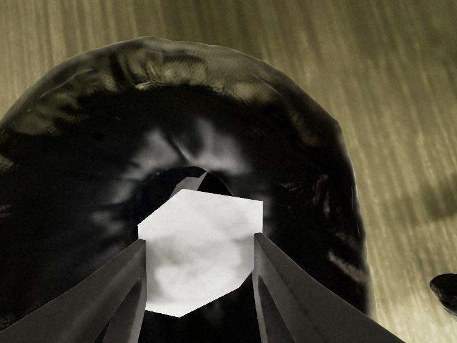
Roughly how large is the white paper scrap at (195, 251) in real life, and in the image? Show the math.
True span: about 4.4 cm
Edge pixels: (186, 313), (205, 192)
Span in pixels = sqrt((205 - 186)^2 + (313 - 192)^2) = 122 px
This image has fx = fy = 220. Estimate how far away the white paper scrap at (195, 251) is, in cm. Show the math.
Distance = focal length * true span / span in pixels = 220 * 4.4 / 122 = 7.9 cm
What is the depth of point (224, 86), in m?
0.134
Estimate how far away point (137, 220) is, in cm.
31.7
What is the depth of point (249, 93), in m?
0.131
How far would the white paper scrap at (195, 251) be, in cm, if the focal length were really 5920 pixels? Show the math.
Distance = focal length * true span / span in pixels = 5920 * 4.4 / 122 = 213.5 cm
